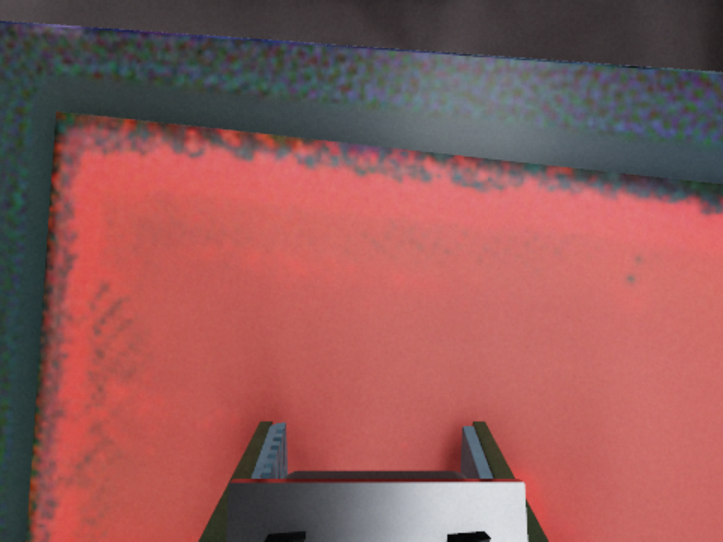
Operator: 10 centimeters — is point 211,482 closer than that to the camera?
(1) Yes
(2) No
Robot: (2) No
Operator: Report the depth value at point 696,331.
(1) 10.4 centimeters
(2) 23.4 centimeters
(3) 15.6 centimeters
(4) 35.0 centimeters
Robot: (3) 15.6 centimeters
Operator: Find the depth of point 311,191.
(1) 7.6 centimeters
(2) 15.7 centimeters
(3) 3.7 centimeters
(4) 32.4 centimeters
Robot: (2) 15.7 centimeters
